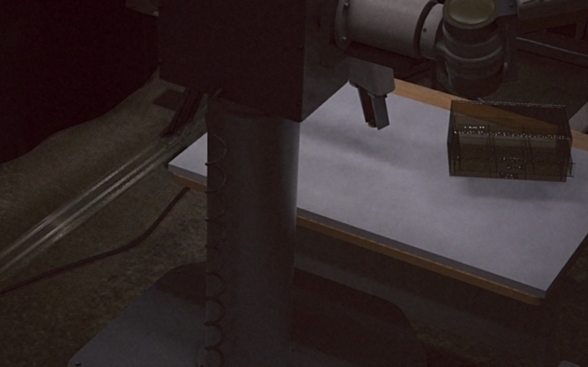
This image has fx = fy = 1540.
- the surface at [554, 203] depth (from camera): 9.7 feet.
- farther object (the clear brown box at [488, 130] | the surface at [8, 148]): The surface at [8, 148].
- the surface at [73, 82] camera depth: 13.9 feet.
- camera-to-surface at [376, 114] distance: 9.8 feet.
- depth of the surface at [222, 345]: 9.1 feet.
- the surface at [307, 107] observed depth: 8.0 feet.
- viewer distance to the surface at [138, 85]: 14.7 feet.
